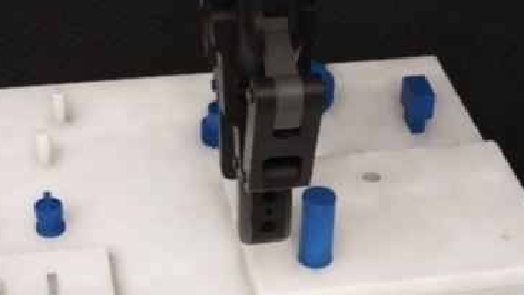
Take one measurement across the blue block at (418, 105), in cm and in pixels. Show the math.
Actual size: about 3.1 cm
Opposite edges: (418, 76), (418, 133)
Size in pixels = 133 - 76 = 57 px
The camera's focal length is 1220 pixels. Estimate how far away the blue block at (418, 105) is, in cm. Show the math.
Distance from the camera = focal length * actual size / size in pixels = 1220 * 3.1 / 57 = 66.4 cm
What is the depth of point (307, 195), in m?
0.554
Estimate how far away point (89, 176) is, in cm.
64.1
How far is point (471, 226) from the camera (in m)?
0.601
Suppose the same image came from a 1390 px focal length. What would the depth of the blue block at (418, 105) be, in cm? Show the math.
Distance from the camera = focal length * actual size / size in pixels = 1390 * 3.1 / 57 = 75.6 cm
